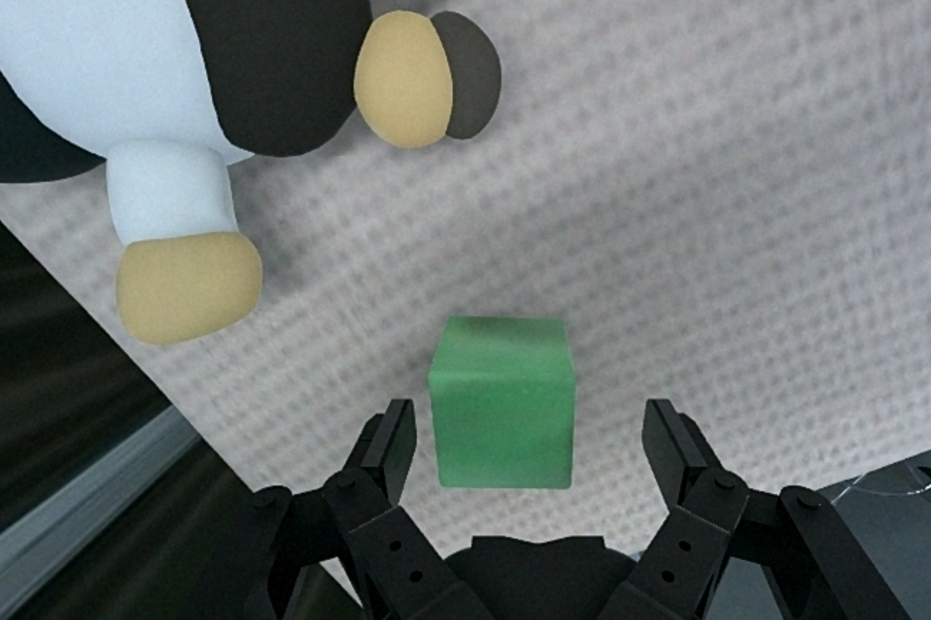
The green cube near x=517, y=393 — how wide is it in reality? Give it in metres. 0.052
